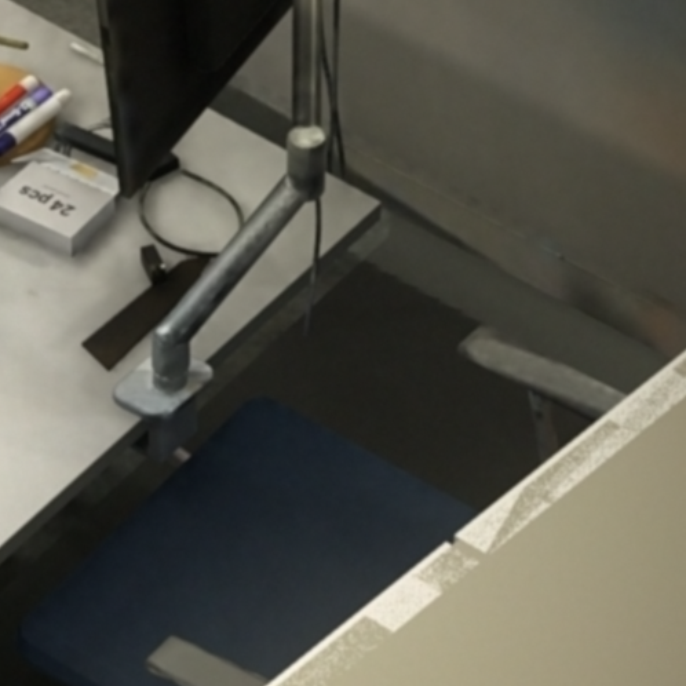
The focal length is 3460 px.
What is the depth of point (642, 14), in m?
4.214
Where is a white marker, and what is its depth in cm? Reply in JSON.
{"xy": [22, 127], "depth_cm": 386.3}
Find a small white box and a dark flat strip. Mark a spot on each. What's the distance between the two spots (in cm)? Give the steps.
Small white box: pixel (73, 216), depth ≈ 376.5 cm
Dark flat strip: pixel (178, 278), depth ≈ 373.8 cm
Gap across the image ≈ 13.3 cm
Depth gap = 376.5 − 373.8 = 2.7 cm
Total distance = √(gap across the image² + depth gap²) = √(13.3² + 2.7²) = 13.6 cm
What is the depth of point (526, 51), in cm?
439.1
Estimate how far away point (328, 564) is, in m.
3.835
